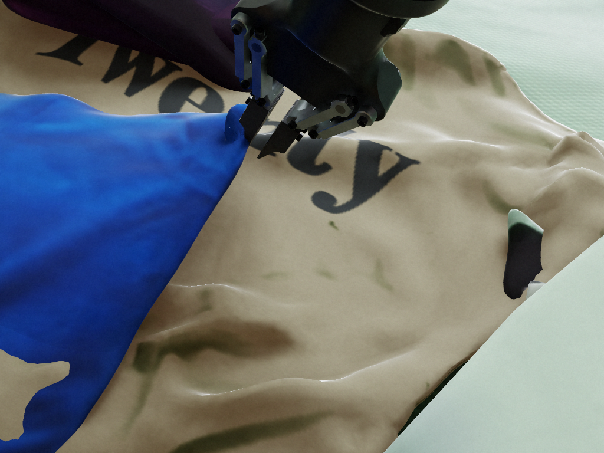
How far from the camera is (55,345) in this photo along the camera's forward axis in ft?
1.122

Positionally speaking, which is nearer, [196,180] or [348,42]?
[348,42]

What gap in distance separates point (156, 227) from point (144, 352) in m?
0.069

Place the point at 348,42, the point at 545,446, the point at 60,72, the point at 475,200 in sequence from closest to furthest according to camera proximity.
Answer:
the point at 545,446, the point at 348,42, the point at 475,200, the point at 60,72

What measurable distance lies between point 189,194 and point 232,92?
0.533ft

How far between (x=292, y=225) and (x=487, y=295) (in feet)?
0.412

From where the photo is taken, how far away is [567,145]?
18.10 inches

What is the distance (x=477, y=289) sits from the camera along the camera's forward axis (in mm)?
384

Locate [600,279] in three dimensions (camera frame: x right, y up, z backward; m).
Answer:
(0.154, -0.027, -0.356)

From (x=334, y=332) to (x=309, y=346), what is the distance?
0.055 feet

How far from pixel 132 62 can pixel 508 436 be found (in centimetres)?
40.5

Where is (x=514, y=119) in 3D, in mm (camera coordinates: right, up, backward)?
(157, 79, -513)

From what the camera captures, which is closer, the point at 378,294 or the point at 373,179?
the point at 378,294

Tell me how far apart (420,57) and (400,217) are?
0.196m

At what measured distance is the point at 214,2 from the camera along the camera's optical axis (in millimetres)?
552

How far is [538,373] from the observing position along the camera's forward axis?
310mm

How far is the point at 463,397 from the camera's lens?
29.6 cm

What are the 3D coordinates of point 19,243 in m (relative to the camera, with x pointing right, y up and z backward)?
(-0.152, -0.009, -0.373)

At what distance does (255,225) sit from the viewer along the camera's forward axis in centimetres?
42.7

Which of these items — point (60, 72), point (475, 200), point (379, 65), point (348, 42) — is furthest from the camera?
point (60, 72)

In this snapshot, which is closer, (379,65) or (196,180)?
(379,65)

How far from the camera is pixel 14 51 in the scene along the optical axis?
542 mm

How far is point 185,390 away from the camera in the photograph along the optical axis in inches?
12.69
